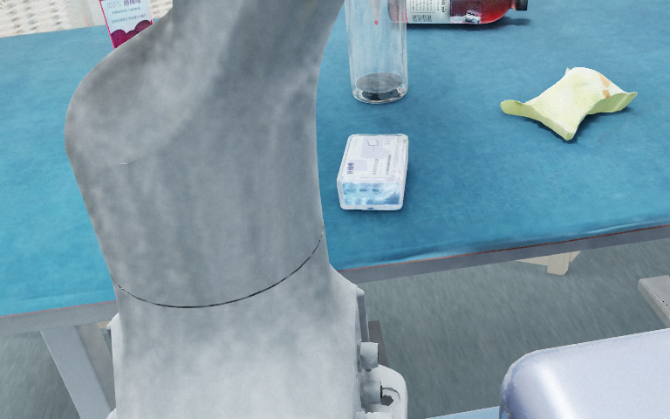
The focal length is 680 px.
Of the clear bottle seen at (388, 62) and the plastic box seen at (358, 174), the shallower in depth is the plastic box.
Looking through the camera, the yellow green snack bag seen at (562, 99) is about 701 mm away.
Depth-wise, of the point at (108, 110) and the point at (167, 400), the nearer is the point at (108, 110).
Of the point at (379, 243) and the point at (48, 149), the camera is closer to the point at (379, 243).
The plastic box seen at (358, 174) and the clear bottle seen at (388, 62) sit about 203 mm from each other.
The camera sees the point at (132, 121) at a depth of 258 mm.
